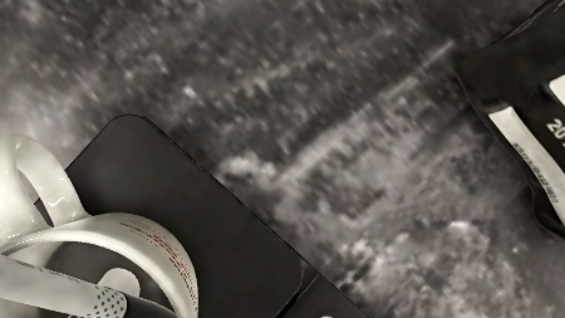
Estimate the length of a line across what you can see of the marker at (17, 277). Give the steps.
True size ≈ 1.2 cm
Endpoints: (12, 300), (21, 261)
Size in pixels = √((21 - 12)² + (300 - 261)²) = 40 px
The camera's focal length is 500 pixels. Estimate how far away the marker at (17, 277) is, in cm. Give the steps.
Depth = focal length · true size / size in pixels = 500 · 1.2 / 40 = 15.0 cm
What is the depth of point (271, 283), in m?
0.25
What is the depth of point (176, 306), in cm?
15.4
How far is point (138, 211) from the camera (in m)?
0.25
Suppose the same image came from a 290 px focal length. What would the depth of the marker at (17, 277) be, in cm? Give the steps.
Depth = focal length · true size / size in pixels = 290 · 1.2 / 40 = 8.7 cm
